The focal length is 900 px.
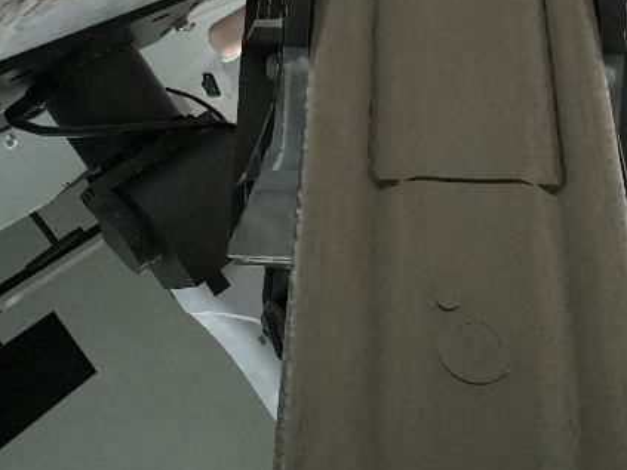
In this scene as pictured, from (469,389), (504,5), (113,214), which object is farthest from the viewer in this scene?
(113,214)

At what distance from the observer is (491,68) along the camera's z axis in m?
0.126

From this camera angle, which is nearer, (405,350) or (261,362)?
(405,350)

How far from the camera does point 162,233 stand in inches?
18.42

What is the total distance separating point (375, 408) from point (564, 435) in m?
0.021

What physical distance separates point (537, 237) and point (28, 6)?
32.5cm

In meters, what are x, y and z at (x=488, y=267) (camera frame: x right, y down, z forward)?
(0.022, 0.004, 0.111)

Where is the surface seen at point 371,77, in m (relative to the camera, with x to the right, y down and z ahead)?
(0.009, -0.024, 0.133)

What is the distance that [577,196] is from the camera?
0.390 ft

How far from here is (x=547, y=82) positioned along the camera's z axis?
129mm

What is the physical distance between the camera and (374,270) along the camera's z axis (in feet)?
0.376

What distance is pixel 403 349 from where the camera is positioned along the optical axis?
10.7cm

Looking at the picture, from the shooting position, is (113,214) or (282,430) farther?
(113,214)

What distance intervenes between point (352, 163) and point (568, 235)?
30 millimetres

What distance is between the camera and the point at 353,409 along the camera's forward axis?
106 millimetres

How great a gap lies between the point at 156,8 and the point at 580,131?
433mm

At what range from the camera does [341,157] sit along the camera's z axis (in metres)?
0.124
